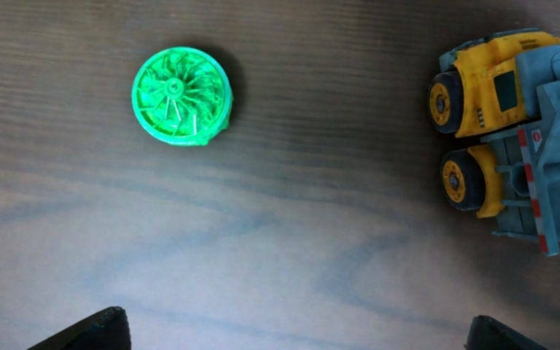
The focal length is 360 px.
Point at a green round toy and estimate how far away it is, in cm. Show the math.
Location: (176, 82)
Edges: (132, 96), (232, 96)
Size in the image = 232 - 132 = 100 px
Physical size ~ 5.2 cm
Depth = focal length * physical size / size in the image = 360 * 5.2 / 100 = 18.7 cm
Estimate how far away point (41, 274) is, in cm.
20.1
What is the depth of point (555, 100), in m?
0.128
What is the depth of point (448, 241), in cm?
20.4
